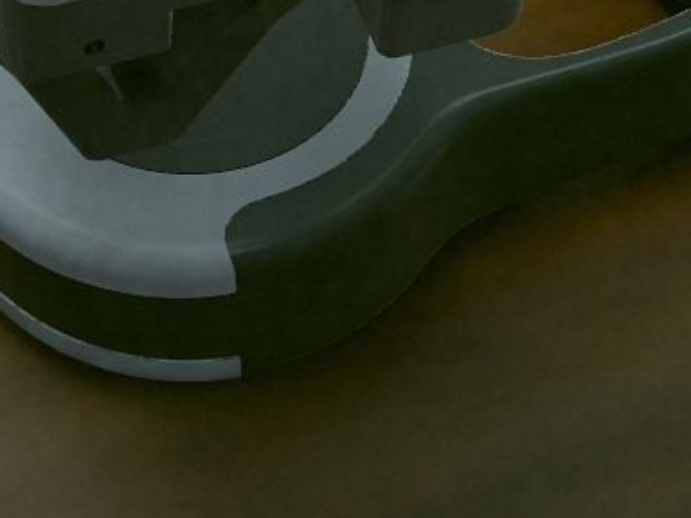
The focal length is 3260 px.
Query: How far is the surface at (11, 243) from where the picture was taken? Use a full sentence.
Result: The surface at (11, 243) sits 52 cm from the camera.
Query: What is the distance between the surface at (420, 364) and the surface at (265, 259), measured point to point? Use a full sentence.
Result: The 3D distance between the surface at (420, 364) and the surface at (265, 259) comes to 4 cm.
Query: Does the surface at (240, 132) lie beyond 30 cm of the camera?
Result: Yep
